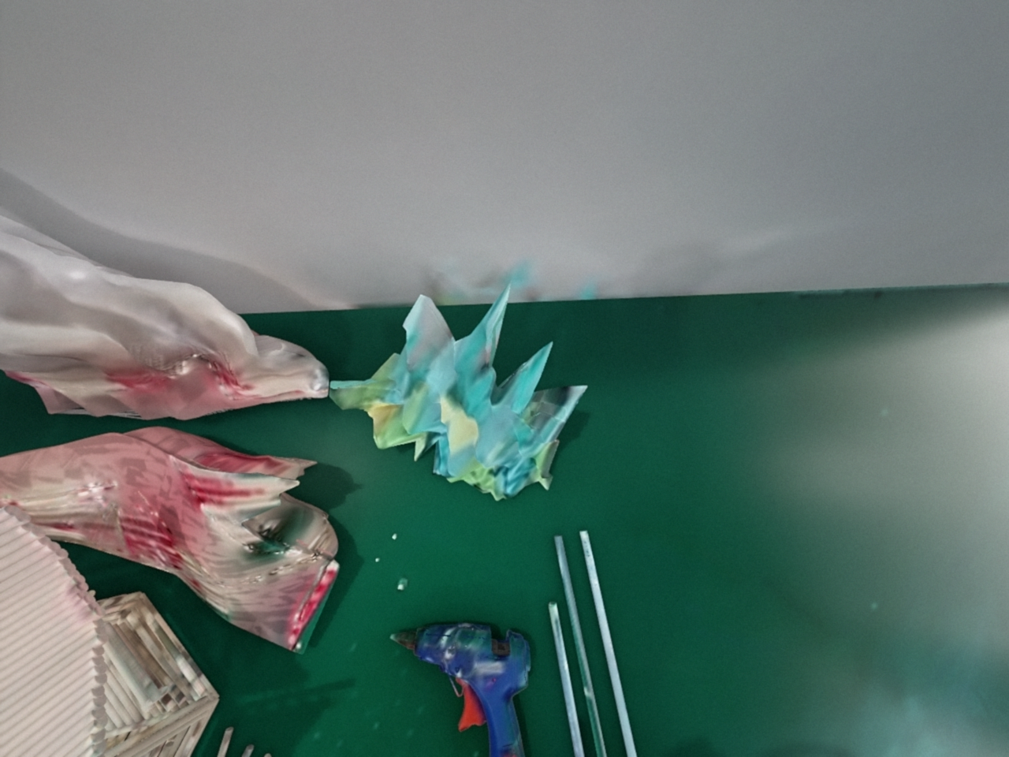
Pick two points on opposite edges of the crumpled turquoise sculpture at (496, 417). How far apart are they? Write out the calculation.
Real size: about 20.7 cm
Edge pixels: (404, 322), (552, 475)
Size in pixels = sqrt((552 - 404)^2 + (475 - 322)^2) = 213 px
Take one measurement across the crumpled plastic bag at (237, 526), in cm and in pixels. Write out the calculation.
Real size: about 22.9 cm
Edge pixels: (56, 445), (338, 571)
Size in pixels = sqrt((338 - 56)^2 + (571 - 445)^2) = 309 px
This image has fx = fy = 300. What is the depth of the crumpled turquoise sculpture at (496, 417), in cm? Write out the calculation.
Distance from the camera = focal length * real size / size in pixels = 300 * 20.7 / 213 = 29.2 cm
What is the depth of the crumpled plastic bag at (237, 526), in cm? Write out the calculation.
Distance from the camera = focal length * real size / size in pixels = 300 * 22.9 / 309 = 22.2 cm
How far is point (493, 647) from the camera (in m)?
0.26
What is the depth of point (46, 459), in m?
0.23
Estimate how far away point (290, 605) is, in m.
0.24
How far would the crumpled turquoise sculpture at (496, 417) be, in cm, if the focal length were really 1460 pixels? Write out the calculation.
Distance from the camera = focal length * real size / size in pixels = 1460 * 20.7 / 213 = 141.9 cm
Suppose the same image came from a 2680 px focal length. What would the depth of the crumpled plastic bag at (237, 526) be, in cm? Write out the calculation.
Distance from the camera = focal length * real size / size in pixels = 2680 * 22.9 / 309 = 198.6 cm
